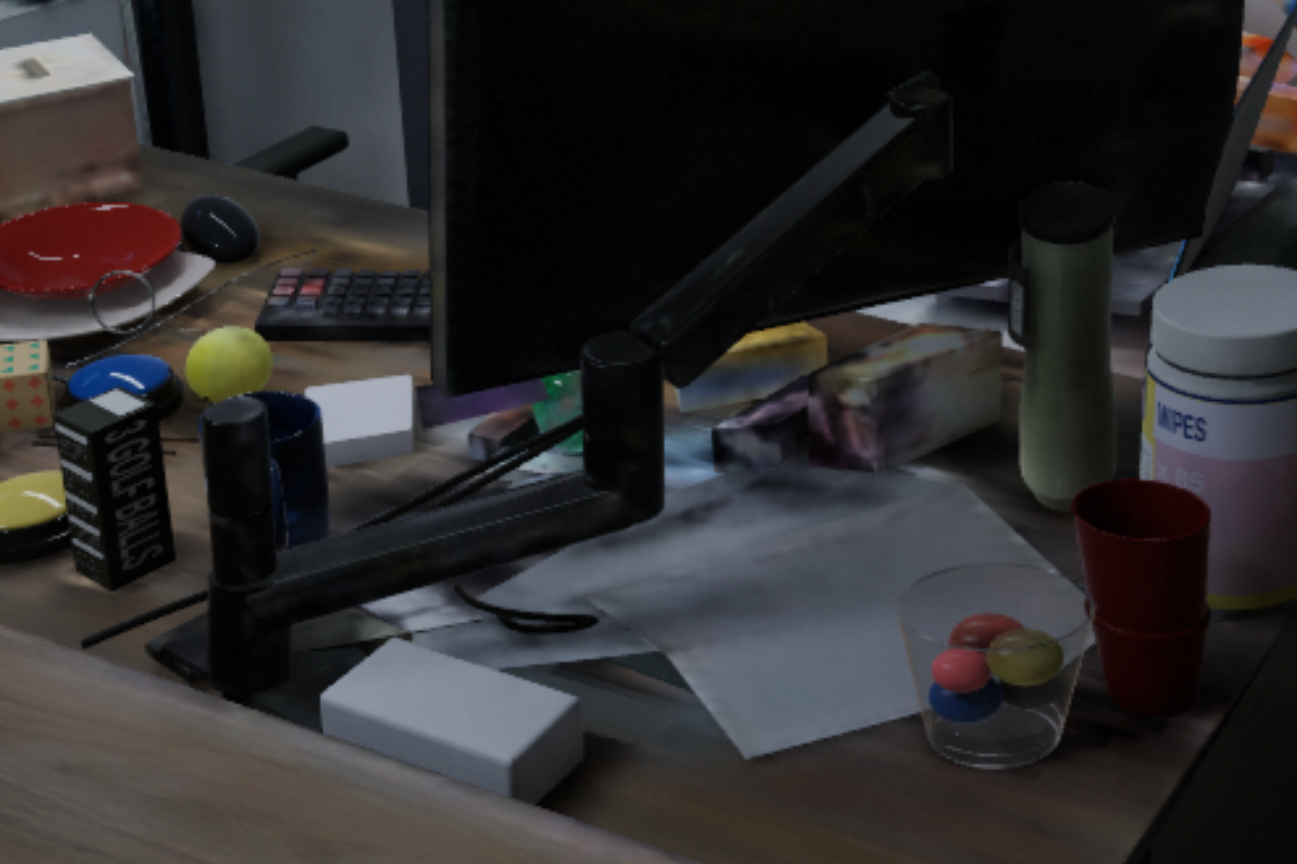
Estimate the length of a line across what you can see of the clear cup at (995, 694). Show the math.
Physical size ≈ 12.0 cm
Opposite edges: (995, 561), (995, 769)
Size in pixels = 769 - 561 = 208 px
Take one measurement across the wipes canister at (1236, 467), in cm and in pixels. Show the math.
Physical size ≈ 22.7 cm
Opposite edges: (1230, 622), (1244, 265)
Size in pixels = √((1244 - 1230)² + (622 - 265)²) = 357 px
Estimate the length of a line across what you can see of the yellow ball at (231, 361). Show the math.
Physical size ≈ 6.3 cm
Opposite edges: (186, 373), (269, 351)
Size in pixels = √((269 - 186)² + (373 - 351)²) = 86 px
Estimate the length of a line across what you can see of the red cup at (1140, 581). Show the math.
Physical size ≈ 13.7 cm
Opposite edges: (1140, 481), (1140, 713)
Size in pixels = 713 - 481 = 232 px
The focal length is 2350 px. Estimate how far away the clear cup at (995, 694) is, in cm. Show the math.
Distance = focal length × physical size / size in pixels = 2350 × 12.0 / 208 = 135.6 cm
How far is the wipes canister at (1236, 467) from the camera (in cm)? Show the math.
Distance = focal length × physical size / size in pixels = 2350 × 22.7 / 357 = 149.4 cm
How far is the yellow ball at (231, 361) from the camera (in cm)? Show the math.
Distance = focal length × physical size / size in pixels = 2350 × 6.3 / 86 = 172.2 cm
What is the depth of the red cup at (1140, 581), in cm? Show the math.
Distance = focal length × physical size / size in pixels = 2350 × 13.7 / 232 = 138.8 cm
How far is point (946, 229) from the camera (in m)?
1.679
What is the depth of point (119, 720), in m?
1.328
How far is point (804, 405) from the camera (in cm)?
170.7
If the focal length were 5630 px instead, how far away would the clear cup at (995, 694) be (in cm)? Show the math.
Distance = focal length × physical size / size in pixels = 5630 × 12.0 / 208 = 324.8 cm
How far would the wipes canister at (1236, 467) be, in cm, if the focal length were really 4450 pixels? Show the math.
Distance = focal length × physical size / size in pixels = 4450 × 22.7 / 357 = 283.0 cm
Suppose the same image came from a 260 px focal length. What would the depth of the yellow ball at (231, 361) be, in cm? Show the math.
Distance = focal length × physical size / size in pixels = 260 × 6.3 / 86 = 19.0 cm
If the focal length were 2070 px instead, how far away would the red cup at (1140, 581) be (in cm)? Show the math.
Distance = focal length × physical size / size in pixels = 2070 × 13.7 / 232 = 122.2 cm
